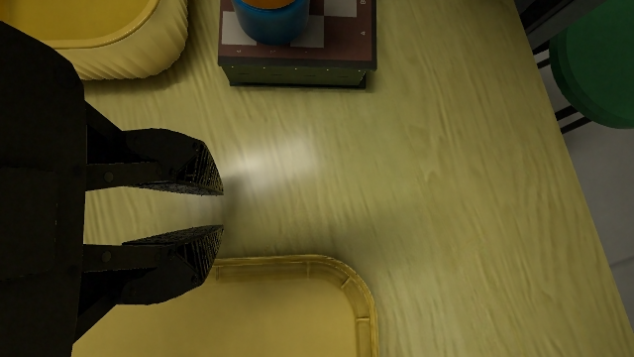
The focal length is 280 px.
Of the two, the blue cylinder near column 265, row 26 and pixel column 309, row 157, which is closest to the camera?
The blue cylinder near column 265, row 26
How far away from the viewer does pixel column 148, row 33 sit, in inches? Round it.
Around 8 in
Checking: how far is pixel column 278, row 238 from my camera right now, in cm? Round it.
Around 23 cm
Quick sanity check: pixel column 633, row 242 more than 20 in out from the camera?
Yes
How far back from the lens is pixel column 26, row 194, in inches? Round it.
Around 2 in
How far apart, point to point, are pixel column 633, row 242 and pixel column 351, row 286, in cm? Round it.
Around 142 cm
